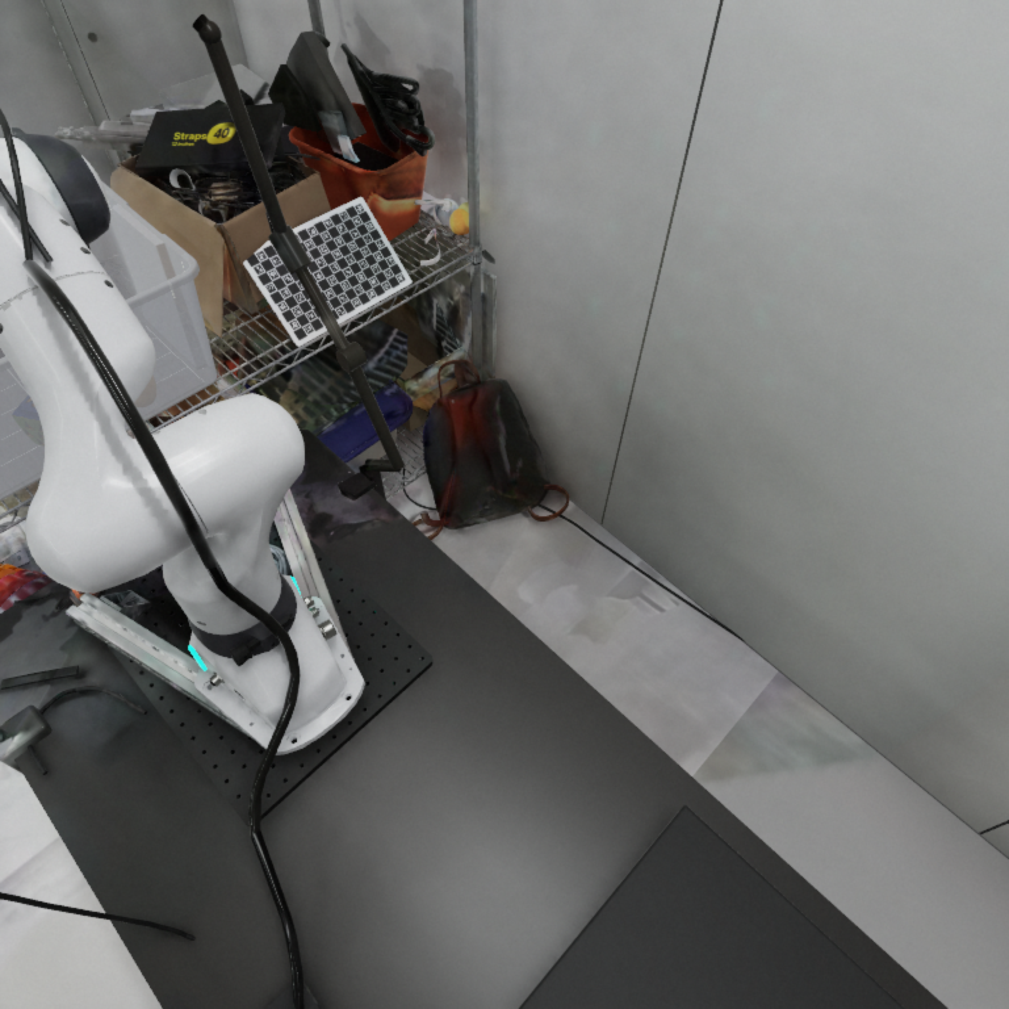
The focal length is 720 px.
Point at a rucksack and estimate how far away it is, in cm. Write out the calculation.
Pixel: (489, 484)
Opposite edges: (467, 360), (492, 520)
Apparent span = √((492 − 467)² + (520 − 360)²) = 162 px
Real span ≈ 44.7 cm
Distance from the camera = focal length × real span ÷ apparent span = 720 × 44.7 ÷ 162 = 198.7 cm
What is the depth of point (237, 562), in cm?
73.5
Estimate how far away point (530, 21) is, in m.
1.29
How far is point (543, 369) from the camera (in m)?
1.86
